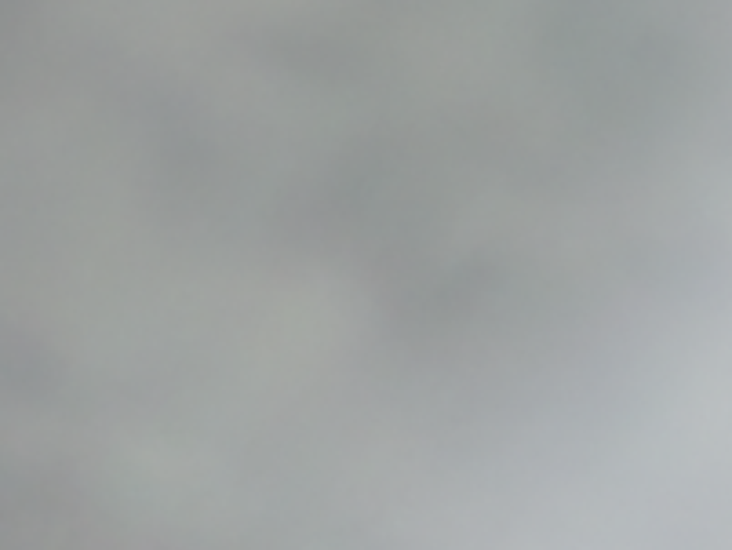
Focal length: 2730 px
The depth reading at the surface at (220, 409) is 0.326 m.
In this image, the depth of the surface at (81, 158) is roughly 0.353 m.
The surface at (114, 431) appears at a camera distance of 0.325 m.
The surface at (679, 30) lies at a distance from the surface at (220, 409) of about 0.083 m.
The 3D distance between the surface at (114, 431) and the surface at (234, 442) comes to 0.015 m.
